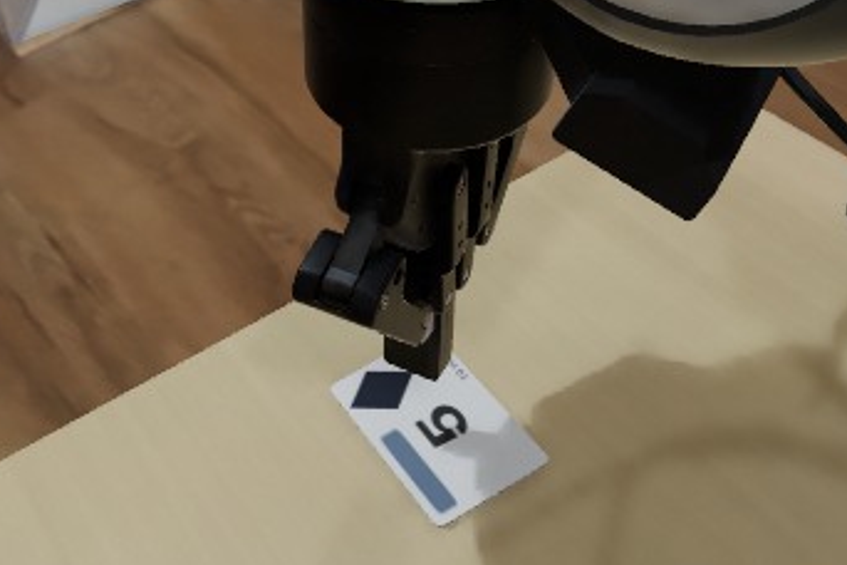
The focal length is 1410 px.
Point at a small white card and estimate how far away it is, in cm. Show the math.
Location: (464, 462)
Edges: (387, 465), (485, 389)
Size in the image = sqrt((485 - 387)^2 + (465 - 389)^2) = 124 px
Actual size ≈ 4.9 cm
Distance from the camera = focal length * actual size / size in the image = 1410 * 4.9 / 124 = 55.7 cm
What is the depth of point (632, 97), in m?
0.317
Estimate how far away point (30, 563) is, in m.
0.519
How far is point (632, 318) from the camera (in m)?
0.550
